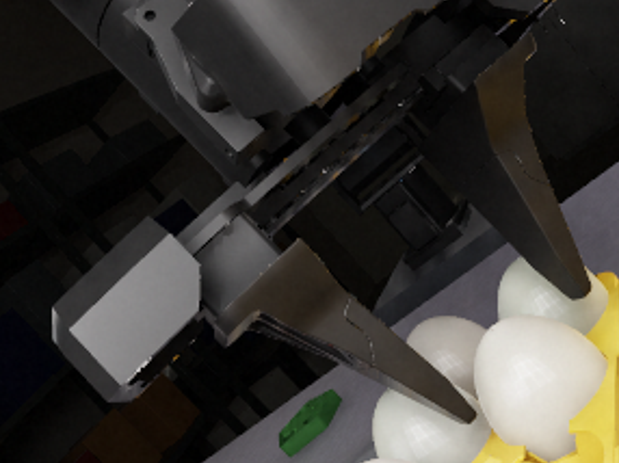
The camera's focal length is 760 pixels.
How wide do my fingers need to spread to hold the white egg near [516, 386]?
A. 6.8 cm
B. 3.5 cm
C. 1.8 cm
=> B.
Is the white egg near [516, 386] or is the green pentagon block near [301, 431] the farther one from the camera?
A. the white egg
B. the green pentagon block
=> B.
